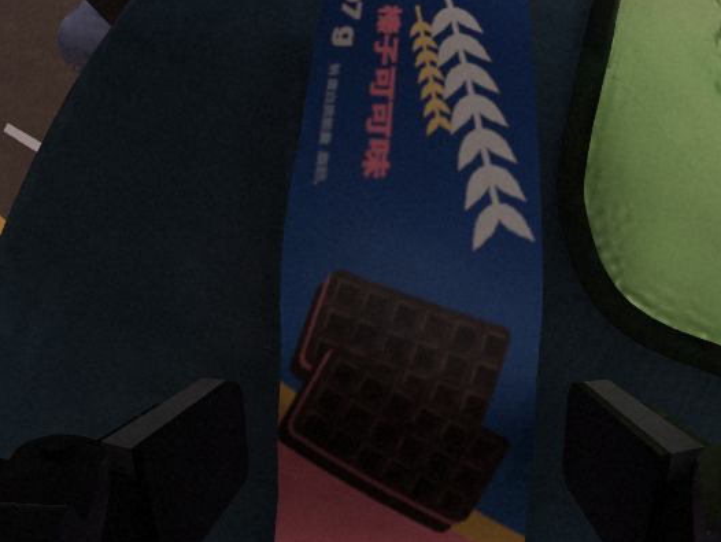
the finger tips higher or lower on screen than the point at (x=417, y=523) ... higher
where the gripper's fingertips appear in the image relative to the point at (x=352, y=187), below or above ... below
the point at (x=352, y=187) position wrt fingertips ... 1.1 cm to the left, then 4.8 cm up, then 1.5 cm forward
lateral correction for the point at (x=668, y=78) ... 9.1 cm to the right
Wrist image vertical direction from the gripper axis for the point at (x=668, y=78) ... up
